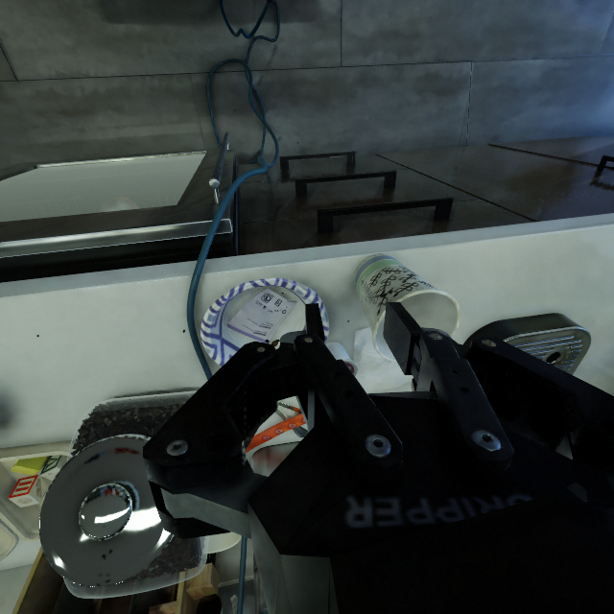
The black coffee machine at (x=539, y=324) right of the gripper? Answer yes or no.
yes

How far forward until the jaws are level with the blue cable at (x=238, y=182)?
about 28.4 cm

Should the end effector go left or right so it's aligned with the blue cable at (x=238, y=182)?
left

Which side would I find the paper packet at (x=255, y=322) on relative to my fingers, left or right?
left

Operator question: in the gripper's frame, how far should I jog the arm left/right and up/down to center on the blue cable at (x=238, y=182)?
9.7 cm to the left, 6.0 cm up

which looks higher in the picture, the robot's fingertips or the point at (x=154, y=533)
the robot's fingertips

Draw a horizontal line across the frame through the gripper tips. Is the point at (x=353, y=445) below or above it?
below

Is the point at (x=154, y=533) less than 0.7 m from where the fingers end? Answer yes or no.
yes

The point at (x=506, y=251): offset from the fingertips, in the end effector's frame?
25.3 cm to the right, 2.4 cm down, 24.5 cm forward

